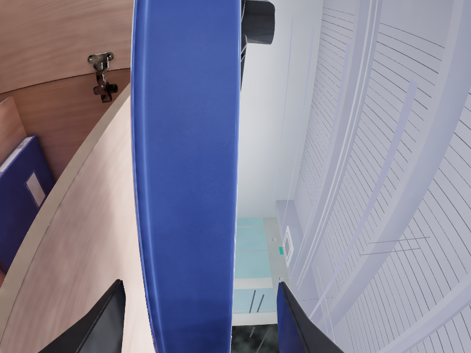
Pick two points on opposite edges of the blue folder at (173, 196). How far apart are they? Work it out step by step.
Physical span ≈ 3.6 cm
Endpoints: (134, 196), (237, 197)
Apparent span = √((237 − 134)² + (197 − 196)²) = 103 px
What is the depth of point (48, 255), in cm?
17.4
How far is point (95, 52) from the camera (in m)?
0.511
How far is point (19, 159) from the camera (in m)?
0.559
